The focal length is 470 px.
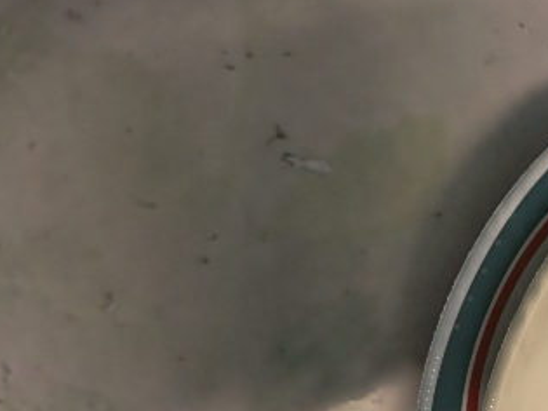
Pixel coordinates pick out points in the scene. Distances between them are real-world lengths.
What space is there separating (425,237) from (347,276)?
0.023m

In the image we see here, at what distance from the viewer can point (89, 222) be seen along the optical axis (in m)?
0.107

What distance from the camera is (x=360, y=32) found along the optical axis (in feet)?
0.356

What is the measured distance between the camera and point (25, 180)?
0.104 meters

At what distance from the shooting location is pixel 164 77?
0.105m

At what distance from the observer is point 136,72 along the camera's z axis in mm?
105

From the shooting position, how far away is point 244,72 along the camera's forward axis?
0.107 meters

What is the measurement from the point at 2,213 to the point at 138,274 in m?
0.039

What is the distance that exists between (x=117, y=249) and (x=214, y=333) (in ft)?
0.102

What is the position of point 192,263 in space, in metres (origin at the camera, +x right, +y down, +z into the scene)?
(-0.020, 0.013, 0.110)

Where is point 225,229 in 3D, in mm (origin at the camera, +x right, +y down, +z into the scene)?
(-12, 5, 110)

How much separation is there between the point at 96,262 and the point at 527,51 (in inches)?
4.97

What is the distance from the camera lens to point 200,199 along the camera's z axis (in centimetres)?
10.9

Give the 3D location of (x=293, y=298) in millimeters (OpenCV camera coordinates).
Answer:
(4, 23, 113)

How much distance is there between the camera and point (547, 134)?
0.116 m

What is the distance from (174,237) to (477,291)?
0.073 metres

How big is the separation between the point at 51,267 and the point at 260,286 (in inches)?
2.06

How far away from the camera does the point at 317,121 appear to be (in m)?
0.110
